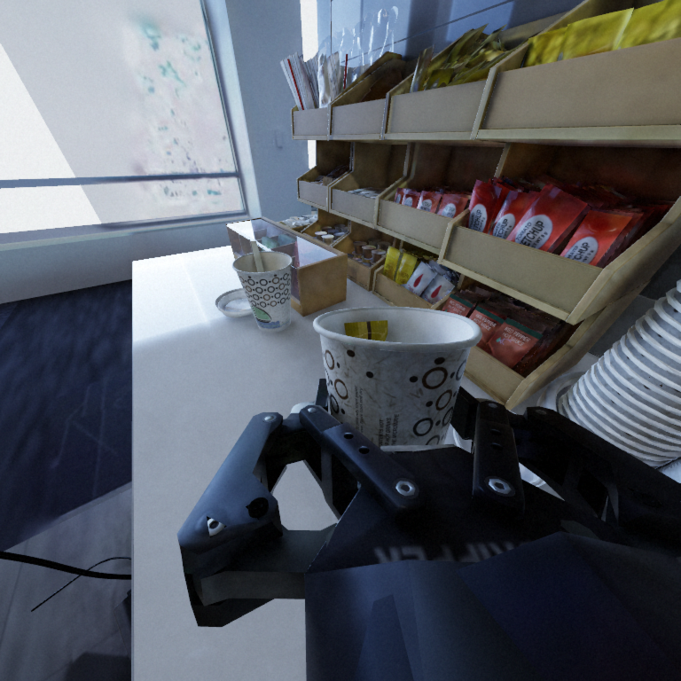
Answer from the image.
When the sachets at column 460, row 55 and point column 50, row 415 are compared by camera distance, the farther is point column 50, row 415.
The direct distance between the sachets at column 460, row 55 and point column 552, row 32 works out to seven inches.
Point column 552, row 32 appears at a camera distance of eight inches.
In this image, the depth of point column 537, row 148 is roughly eleven inches.
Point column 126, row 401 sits fifty-two inches from the camera.
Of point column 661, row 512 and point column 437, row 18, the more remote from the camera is point column 437, row 18.
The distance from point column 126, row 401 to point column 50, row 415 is thirteen inches.
